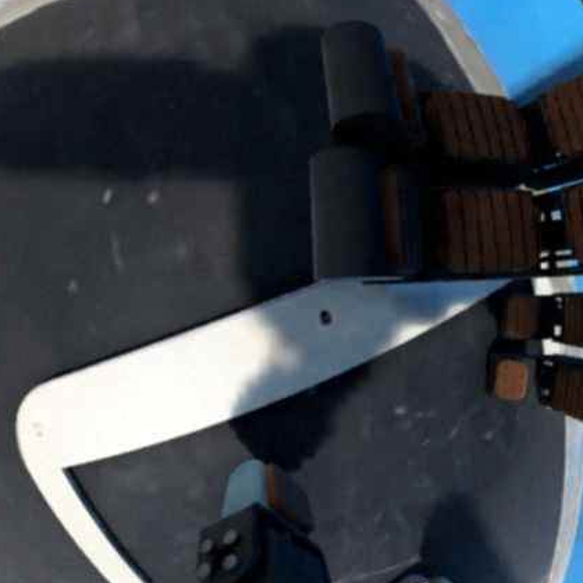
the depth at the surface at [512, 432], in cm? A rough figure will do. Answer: It's roughly 14 cm from the lens.
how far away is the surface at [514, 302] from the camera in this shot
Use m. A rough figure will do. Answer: Roughly 0.12 m.
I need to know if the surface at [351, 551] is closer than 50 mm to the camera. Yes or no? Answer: No.
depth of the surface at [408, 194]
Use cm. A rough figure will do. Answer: 5 cm.
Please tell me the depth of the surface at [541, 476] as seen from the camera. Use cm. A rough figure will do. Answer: It's 14 cm away.
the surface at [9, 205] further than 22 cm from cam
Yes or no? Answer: No.
